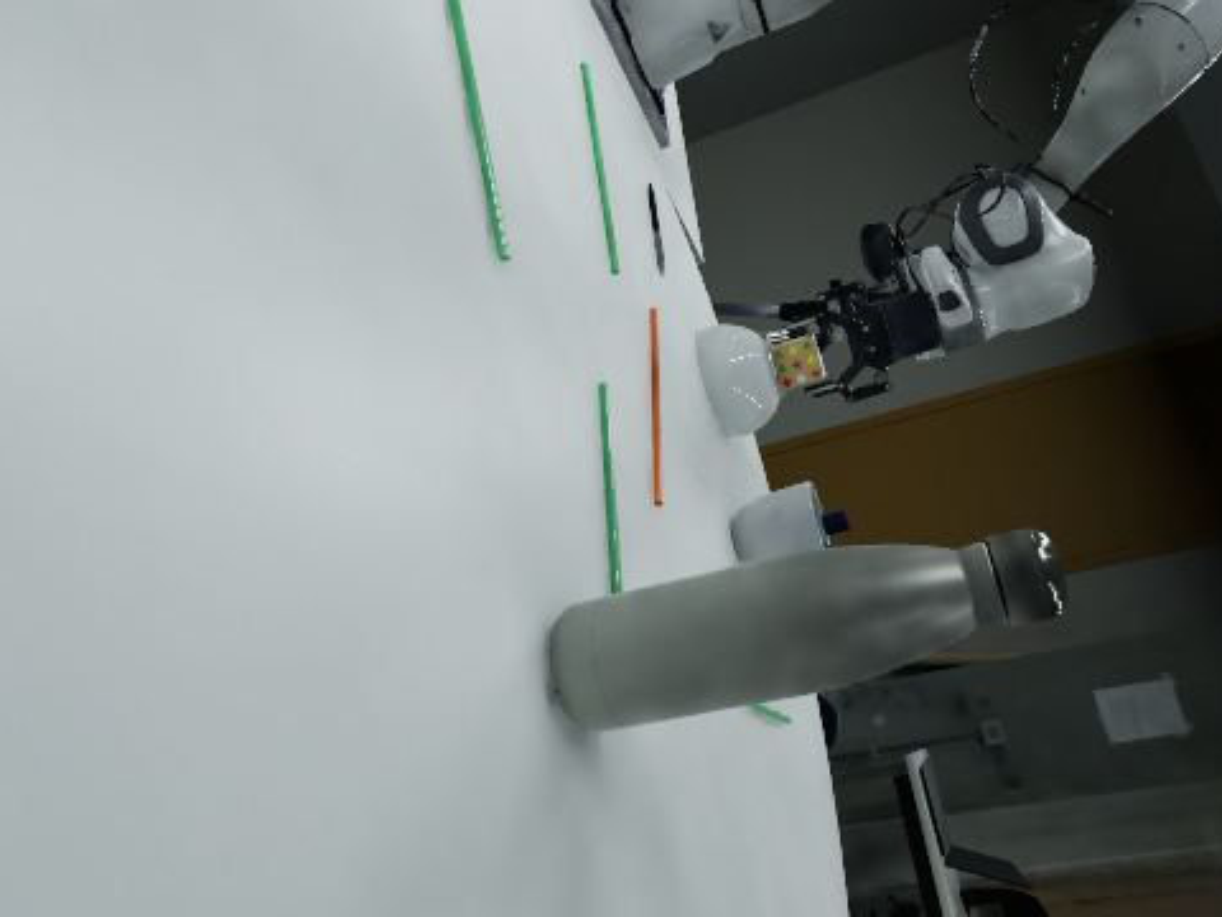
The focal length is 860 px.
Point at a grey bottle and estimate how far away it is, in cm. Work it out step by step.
Position in the image: (724, 635)
Endpoints: (550, 679), (994, 580)
Size in pixels = √((994 - 550)² + (679 - 580)²) = 455 px
Actual size ≈ 22.0 cm
Depth = focal length · actual size / size in pixels = 860 · 22.0 / 455 = 41.6 cm
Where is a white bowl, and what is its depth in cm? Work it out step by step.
Position in the image: (737, 390)
Endpoints: (726, 323), (753, 430)
Size in pixels = √((753 - 726)² + (430 - 323)²) = 110 px
Actual size ≈ 13.7 cm
Depth = focal length · actual size / size in pixels = 860 · 13.7 / 110 = 107.1 cm
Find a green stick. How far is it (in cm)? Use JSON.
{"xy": [462, 57], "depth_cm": 55.1}
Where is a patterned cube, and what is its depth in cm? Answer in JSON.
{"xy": [803, 365], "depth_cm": 104.9}
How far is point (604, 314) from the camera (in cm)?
71.9
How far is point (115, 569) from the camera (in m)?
0.227
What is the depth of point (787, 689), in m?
0.416
